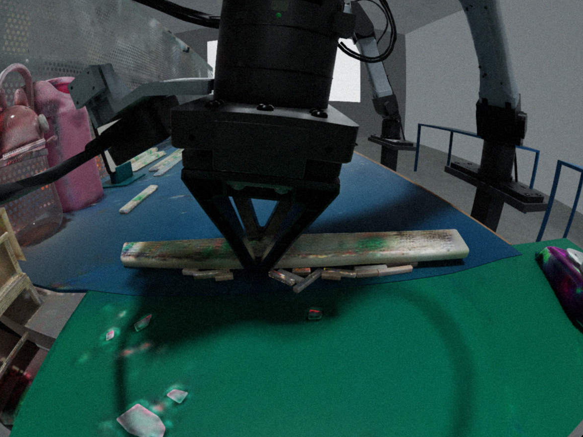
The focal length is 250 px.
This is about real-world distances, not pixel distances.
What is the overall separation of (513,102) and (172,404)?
0.459m

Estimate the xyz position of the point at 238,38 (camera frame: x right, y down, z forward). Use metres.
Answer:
(-0.020, -0.070, 0.079)

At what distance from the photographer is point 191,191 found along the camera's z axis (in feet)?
0.338

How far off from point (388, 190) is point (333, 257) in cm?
19.5

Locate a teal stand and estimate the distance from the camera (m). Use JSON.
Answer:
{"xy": [119, 178], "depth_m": 0.371}

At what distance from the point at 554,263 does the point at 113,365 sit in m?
0.291

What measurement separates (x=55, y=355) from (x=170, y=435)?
0.278ft

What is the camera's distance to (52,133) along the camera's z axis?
0.216 m

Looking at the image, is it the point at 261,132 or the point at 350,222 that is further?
the point at 350,222

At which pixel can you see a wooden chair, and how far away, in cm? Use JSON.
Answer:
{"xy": [14, 285], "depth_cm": 8.6}

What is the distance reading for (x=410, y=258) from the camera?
0.152 metres

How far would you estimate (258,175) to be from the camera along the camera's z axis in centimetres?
9.8

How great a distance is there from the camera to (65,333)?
93 millimetres

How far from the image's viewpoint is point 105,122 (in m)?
0.099

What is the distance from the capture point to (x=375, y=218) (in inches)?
9.08

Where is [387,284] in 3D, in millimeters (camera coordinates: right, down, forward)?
(59, 41, 144)

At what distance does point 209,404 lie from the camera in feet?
0.250

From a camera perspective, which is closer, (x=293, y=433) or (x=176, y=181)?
(x=293, y=433)

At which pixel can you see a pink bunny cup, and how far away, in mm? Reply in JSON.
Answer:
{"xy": [20, 148], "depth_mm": 138}

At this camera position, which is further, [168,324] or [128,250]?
[128,250]
